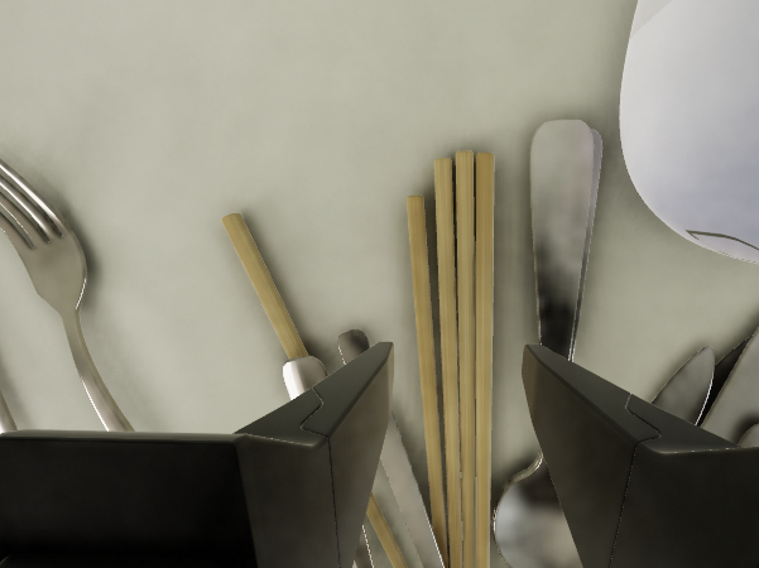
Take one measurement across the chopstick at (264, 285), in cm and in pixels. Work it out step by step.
Physical size ≈ 5.6 cm
Opposite edges: (229, 214), (299, 356)
Size in the image = √((299 − 229)² + (356 − 214)²) = 158 px
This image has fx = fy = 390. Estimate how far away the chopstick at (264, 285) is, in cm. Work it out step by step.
Depth = focal length × physical size ÷ size in the image = 390 × 5.6 ÷ 158 = 13.8 cm
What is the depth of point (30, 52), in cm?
13.1
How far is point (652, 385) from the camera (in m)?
0.144
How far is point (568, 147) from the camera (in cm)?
12.4
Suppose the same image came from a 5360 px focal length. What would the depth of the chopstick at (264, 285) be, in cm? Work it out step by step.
Depth = focal length × physical size ÷ size in the image = 5360 × 5.6 ÷ 158 = 190.0 cm
